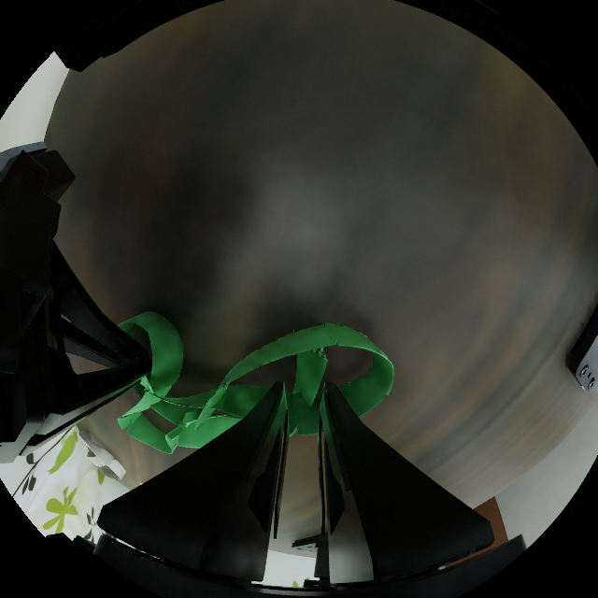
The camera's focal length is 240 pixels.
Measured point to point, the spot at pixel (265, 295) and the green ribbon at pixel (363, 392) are 6.2 centimetres apart.
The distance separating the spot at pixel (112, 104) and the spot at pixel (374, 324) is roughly 18.9 centimetres.
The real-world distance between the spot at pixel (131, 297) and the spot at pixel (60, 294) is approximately 5.5 centimetres.
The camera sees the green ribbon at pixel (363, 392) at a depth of 10.1 centimetres.
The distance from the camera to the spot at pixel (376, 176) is 8.0 centimetres.
